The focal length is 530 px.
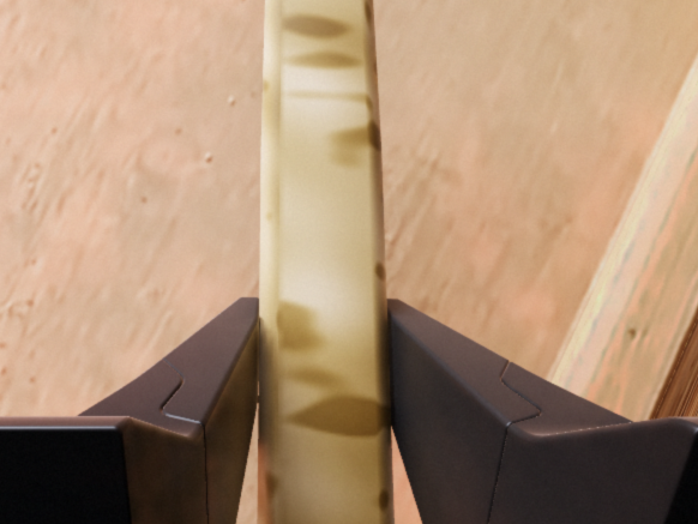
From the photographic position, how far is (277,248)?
0.310ft

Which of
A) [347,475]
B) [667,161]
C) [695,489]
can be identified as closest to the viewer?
[695,489]

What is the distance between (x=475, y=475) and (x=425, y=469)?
0.017 m

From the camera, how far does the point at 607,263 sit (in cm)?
20.5

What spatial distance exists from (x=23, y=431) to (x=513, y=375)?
6.1cm

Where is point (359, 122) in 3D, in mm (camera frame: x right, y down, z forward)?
(1, -26, 98)

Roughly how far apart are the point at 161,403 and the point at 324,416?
0.038 metres

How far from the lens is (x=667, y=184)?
0.208 meters

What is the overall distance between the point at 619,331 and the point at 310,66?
0.511 ft

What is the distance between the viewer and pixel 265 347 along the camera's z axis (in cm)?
9.5

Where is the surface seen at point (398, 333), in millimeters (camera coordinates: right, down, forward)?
(8, 12, 94)

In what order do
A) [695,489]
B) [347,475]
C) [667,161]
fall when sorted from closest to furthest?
[695,489], [347,475], [667,161]

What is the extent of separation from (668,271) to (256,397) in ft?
0.558

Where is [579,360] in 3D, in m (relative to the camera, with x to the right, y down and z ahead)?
(0.078, 0.034, 0.197)

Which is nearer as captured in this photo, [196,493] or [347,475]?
[196,493]

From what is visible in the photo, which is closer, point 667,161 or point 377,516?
point 377,516

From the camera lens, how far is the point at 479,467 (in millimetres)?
70

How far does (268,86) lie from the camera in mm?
99

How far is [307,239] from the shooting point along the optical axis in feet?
0.312

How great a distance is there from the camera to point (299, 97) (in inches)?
3.82

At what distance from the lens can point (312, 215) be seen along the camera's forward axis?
0.314 feet
